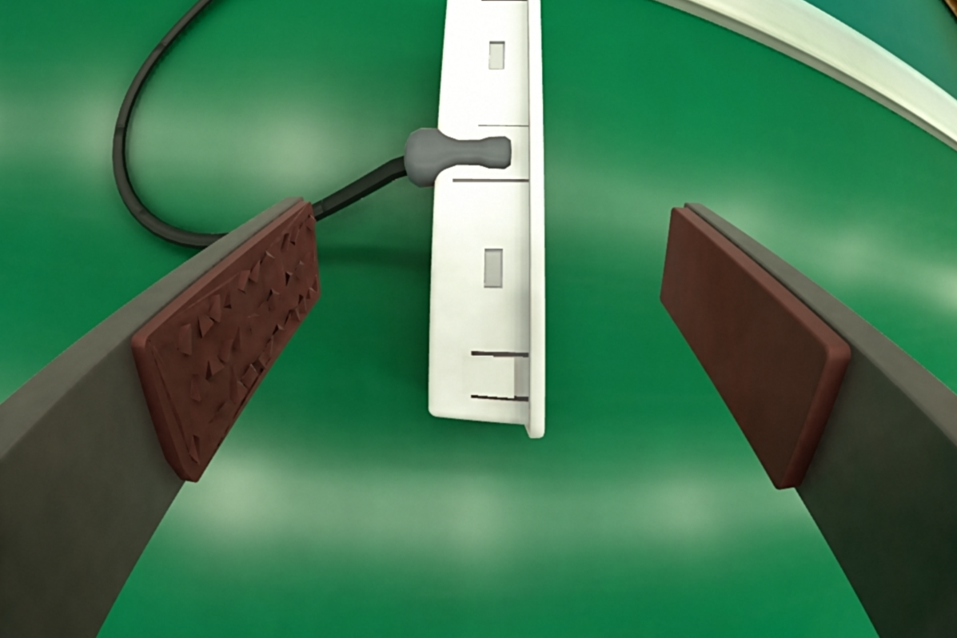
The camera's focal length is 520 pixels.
Prompt: In this image, is the black cable at (118, 155) less than 19 cm from the tips of the fingers? True or false?
Response: true

Prompt: Find the distance between point (511, 238) and the camera. In centimetres, please. Reply in plain English.
Response: Point (511, 238) sits 12.6 cm from the camera.

Prompt: Looking at the image, is point (69, 157) situated on the gripper's left or right? Reply in plain English.
Response: Aligning the TCP with point (69, 157) requires a shift to the left.

Prompt: Compute the lateral displacement of point (511, 238) from the center of the fingertips. In centimetres, please. Reply in plain English.
Response: In the left-right direction, point (511, 238) is displaced from the claw by 0.4 cm right.

Prompt: Relative to the claw's center line in the wrist camera, how far up or down is point (69, 157), in centimetres? Reply in plain English.
Response: Measured in the wrist cam image, point (69, 157)'s vertical distance from the end effector's aim line is 1.9 cm up.

